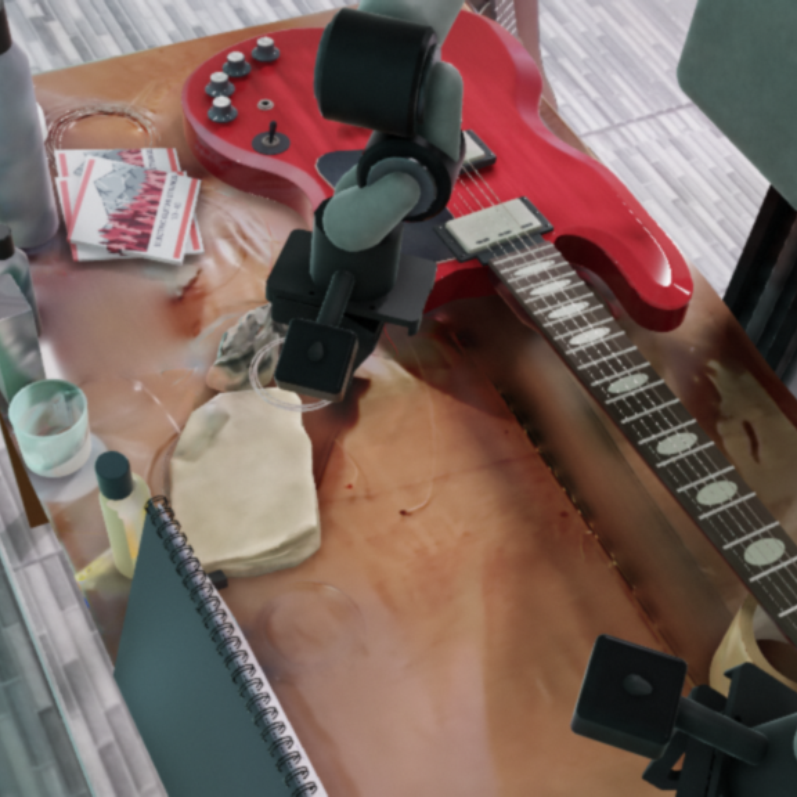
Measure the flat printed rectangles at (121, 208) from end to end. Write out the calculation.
Real span: about 9.8 cm
Endpoints: (76, 198), (192, 224)
Span in pixels = sqrt((192 - 76)^2 + (224 - 198)^2) = 119 px
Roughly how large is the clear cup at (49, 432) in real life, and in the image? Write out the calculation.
Real span: about 6.9 cm
Endpoints: (45, 379), (54, 477)
Span in pixels = sqrt((54 - 45)^2 + (477 - 379)^2) = 98 px
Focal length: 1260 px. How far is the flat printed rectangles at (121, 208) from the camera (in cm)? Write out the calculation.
Distance from the camera = focal length * real span / span in pixels = 1260 * 9.8 / 119 = 103.8 cm
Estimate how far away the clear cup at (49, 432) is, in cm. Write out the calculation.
Distance from the camera = focal length * real span / span in pixels = 1260 * 6.9 / 98 = 88.7 cm
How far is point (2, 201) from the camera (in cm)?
96.7
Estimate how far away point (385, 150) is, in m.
0.728
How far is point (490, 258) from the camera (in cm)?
98.3
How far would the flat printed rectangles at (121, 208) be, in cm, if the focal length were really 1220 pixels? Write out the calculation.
Distance from the camera = focal length * real span / span in pixels = 1220 * 9.8 / 119 = 100.5 cm
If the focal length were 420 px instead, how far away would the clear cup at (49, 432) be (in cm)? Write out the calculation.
Distance from the camera = focal length * real span / span in pixels = 420 * 6.9 / 98 = 29.6 cm
